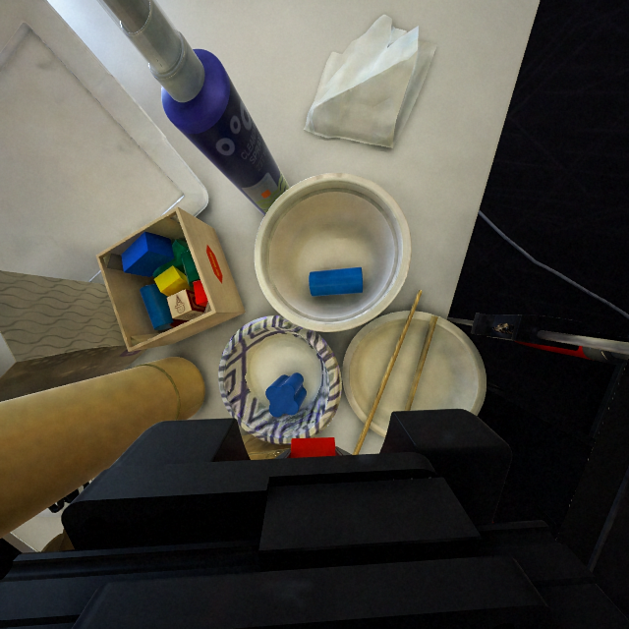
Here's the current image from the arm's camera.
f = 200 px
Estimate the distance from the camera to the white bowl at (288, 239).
Approx. 9.3 inches

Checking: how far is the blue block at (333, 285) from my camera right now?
Approx. 8.6 inches

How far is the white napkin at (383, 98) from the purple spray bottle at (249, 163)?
Approx. 6.8 inches

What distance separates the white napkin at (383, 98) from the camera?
Approx. 8.4 inches

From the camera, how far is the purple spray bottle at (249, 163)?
Approx. 6.8 inches

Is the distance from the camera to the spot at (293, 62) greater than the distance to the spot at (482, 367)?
Yep

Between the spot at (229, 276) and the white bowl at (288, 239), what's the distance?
Approx. 3.9 inches

